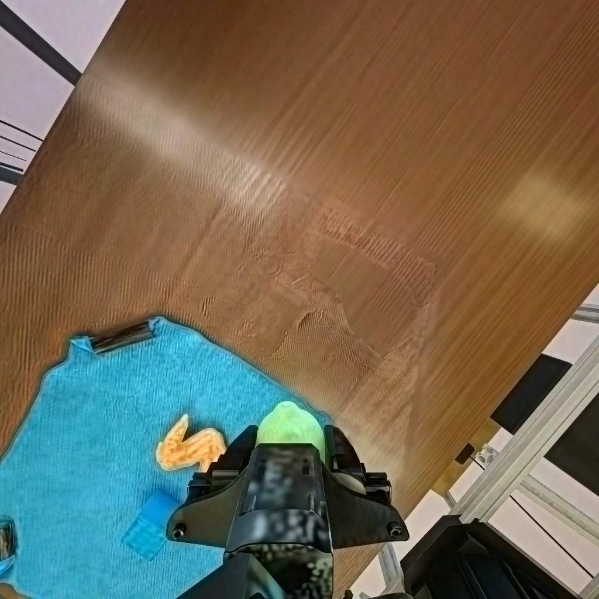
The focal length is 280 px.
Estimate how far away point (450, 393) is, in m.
0.234
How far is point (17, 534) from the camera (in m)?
0.251
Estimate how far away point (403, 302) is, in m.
0.228
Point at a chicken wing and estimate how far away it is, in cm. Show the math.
Location: (202, 444)
Endpoints: (173, 469), (208, 428)
Apparent span = √((208 − 173)² + (469 − 428)²) = 54 px
Actual span ≈ 4.4 cm
Distance = focal length × actual span ÷ apparent span = 280 × 4.4 ÷ 54 = 22.8 cm
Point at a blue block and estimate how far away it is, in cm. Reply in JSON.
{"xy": [145, 539], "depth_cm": 21.6}
